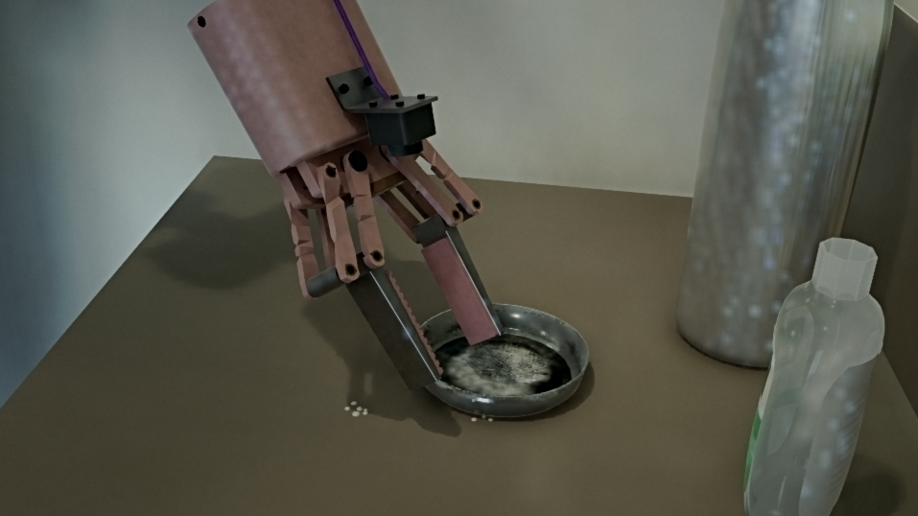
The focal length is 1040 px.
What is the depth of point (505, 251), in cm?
71.0
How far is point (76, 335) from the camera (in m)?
0.569
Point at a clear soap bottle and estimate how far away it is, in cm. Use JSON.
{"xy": [808, 444], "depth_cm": 43.6}
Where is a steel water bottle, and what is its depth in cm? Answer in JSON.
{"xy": [750, 156], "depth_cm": 55.1}
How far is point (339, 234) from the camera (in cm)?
47.1
